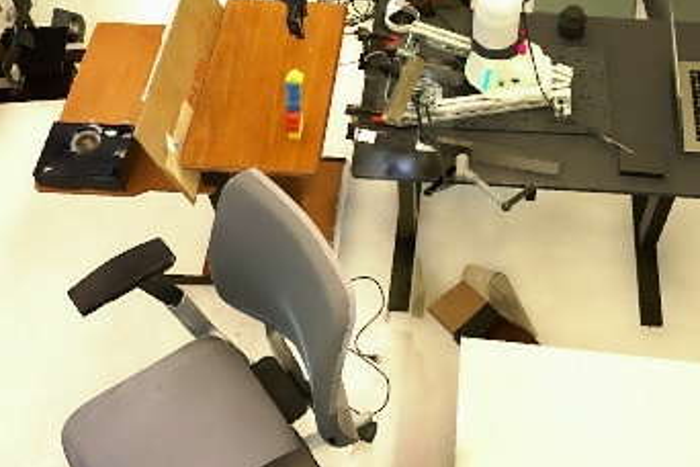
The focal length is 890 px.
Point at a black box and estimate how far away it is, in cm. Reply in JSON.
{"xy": [113, 150], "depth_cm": 232.4}
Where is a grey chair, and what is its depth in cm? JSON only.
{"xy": [197, 433], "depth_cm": 202.3}
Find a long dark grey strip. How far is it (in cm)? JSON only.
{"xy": [479, 154], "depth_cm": 220.4}
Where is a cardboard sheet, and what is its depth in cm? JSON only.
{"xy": [164, 101], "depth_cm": 220.6}
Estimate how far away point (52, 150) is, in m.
2.320
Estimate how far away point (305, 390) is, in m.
2.184
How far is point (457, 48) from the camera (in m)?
2.378
